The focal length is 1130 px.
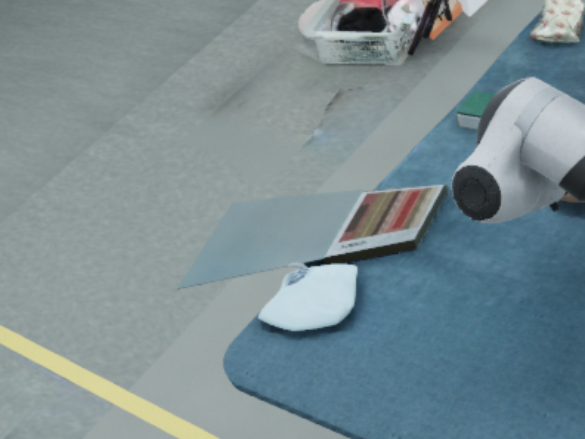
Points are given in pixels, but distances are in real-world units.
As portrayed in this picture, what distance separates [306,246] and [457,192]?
19.81 inches

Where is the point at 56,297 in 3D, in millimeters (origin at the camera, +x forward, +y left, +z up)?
(3142, 657, -218)

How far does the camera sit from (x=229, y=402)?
8.775ft

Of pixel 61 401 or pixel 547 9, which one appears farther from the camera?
pixel 61 401

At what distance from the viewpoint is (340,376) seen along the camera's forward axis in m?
1.629

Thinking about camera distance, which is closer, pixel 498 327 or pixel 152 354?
pixel 498 327

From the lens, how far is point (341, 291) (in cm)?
171.6

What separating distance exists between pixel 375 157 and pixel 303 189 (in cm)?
23.2

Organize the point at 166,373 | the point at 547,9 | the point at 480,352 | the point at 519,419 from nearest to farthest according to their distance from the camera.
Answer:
the point at 519,419 → the point at 480,352 → the point at 547,9 → the point at 166,373

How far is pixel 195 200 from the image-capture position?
3332 millimetres

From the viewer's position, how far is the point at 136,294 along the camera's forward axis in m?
3.065

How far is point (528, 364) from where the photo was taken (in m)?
1.560

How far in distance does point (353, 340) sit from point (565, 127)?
1.687ft

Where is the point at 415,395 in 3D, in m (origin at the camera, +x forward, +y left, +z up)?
(1.567, -0.170, -0.242)

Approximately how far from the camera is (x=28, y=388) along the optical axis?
113.65 inches

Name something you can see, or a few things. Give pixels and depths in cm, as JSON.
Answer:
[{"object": "cream wrapped packet", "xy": [557, 12], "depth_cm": 218.1}, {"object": "striped red-brown box", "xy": [318, 216], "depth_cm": 188.7}]

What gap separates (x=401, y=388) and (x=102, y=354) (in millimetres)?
1483

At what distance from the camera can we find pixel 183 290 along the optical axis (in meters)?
3.030
